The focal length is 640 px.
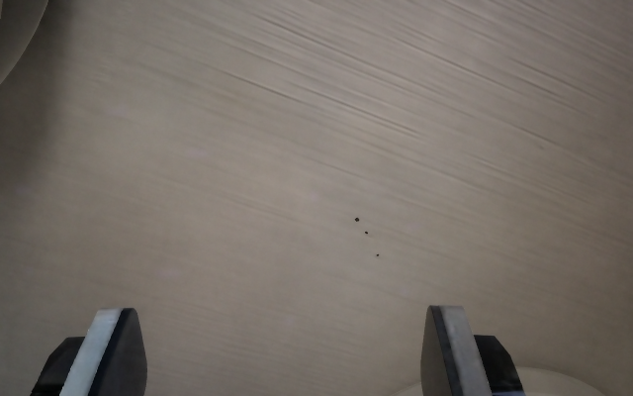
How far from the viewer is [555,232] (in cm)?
34.7

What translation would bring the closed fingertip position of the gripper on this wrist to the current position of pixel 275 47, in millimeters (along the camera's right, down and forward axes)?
(-12, -91, 146)

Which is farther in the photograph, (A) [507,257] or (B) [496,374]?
(A) [507,257]

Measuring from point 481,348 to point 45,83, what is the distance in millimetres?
233

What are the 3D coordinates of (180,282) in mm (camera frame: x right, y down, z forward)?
(-73, 45, 343)

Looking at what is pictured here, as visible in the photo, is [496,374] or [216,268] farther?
[216,268]

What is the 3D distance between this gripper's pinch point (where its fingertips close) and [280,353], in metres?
0.252

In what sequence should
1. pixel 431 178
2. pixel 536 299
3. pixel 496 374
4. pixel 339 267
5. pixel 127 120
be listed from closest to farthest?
pixel 496 374, pixel 127 120, pixel 431 178, pixel 339 267, pixel 536 299

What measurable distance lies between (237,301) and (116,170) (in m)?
0.100

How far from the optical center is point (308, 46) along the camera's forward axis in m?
0.281

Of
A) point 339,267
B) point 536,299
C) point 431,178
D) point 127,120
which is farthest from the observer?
point 536,299

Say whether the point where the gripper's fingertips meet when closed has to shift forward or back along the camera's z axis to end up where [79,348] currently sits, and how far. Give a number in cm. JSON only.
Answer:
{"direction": "back", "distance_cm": 2.1}

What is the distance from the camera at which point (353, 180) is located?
1.047 feet

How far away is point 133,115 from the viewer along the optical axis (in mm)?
291

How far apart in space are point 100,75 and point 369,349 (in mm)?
216

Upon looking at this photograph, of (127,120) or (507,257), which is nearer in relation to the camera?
(127,120)

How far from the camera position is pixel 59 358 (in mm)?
116

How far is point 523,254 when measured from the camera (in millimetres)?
353

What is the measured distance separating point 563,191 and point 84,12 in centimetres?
24.6

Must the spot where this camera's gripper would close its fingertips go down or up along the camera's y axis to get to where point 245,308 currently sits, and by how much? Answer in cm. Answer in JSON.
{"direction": "down", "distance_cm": 3.6}

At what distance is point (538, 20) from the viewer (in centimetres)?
28.4

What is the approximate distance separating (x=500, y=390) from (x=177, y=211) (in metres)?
0.235

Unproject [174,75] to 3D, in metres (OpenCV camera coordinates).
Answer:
(-0.063, -0.054, 0.283)

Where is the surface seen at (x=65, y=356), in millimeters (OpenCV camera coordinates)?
(-45, 29, 116)

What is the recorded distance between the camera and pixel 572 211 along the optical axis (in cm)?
34.0

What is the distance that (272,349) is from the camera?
375 millimetres

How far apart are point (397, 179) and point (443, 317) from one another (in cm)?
20.5
